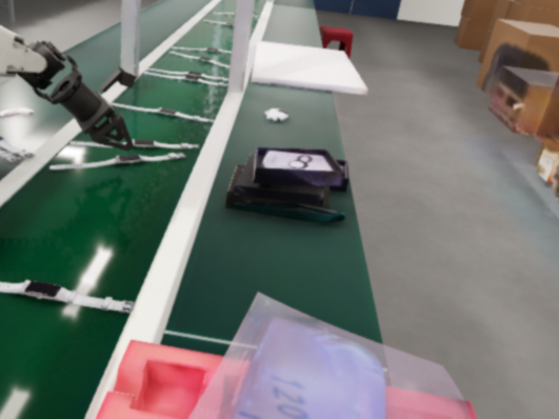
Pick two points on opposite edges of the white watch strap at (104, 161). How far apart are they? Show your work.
Actual span ≈ 27.1 cm
Opposite edges: (49, 167), (183, 154)
Span in the image = √((183 − 49)² + (167 − 154)²) = 135 px
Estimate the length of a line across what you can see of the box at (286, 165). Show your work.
Actual span ≈ 15.8 cm
Opposite edges: (253, 164), (342, 168)
Span in the image = √((342 − 253)² + (168 − 164)²) = 89 px
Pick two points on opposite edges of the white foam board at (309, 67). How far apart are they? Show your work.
Actual span ≈ 36.1 cm
Opposite edges: (253, 61), (358, 73)
Span in the image = √((358 − 253)² + (73 − 61)²) = 106 px
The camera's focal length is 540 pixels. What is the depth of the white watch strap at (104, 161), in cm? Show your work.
Depth = focal length × actual span / span in the image = 540 × 27.1 / 135 = 108.4 cm
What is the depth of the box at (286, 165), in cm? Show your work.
Depth = focal length × actual span / span in the image = 540 × 15.8 / 89 = 95.9 cm
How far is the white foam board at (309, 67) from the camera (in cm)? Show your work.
Depth = focal length × actual span / span in the image = 540 × 36.1 / 106 = 183.9 cm
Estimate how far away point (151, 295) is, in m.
0.706
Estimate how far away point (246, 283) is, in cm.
75.3
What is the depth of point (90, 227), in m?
0.847
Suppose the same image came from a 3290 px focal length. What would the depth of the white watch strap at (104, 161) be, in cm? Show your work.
Depth = focal length × actual span / span in the image = 3290 × 27.1 / 135 = 660.4 cm
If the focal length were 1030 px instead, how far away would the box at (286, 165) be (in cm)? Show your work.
Depth = focal length × actual span / span in the image = 1030 × 15.8 / 89 = 182.9 cm
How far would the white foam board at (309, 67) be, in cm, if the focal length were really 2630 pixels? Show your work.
Depth = focal length × actual span / span in the image = 2630 × 36.1 / 106 = 895.7 cm
